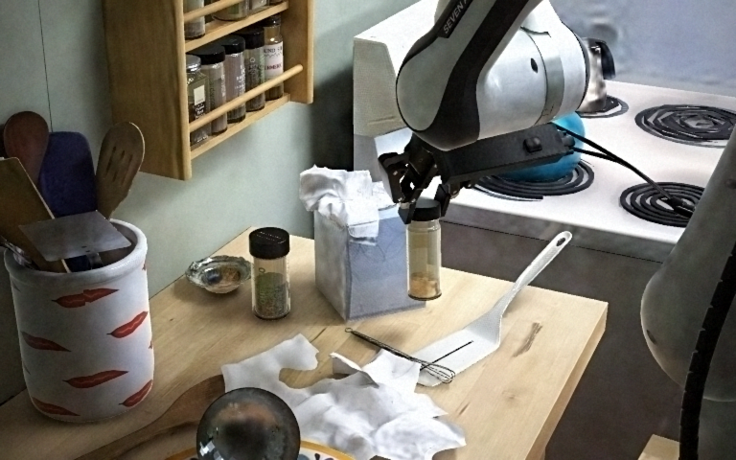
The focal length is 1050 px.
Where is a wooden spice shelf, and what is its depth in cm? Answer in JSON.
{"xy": [133, 64], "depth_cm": 117.0}
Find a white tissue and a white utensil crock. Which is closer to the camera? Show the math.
White tissue: at (322, 186), depth ≈ 131.2 cm
White utensil crock: at (107, 318), depth ≈ 105.3 cm
Depths: 105.3 < 131.2
Answer: white utensil crock
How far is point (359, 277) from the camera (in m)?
1.274
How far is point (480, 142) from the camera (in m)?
1.041
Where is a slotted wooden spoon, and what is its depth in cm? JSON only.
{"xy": [116, 151], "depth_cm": 112.1}
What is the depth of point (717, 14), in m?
2.155
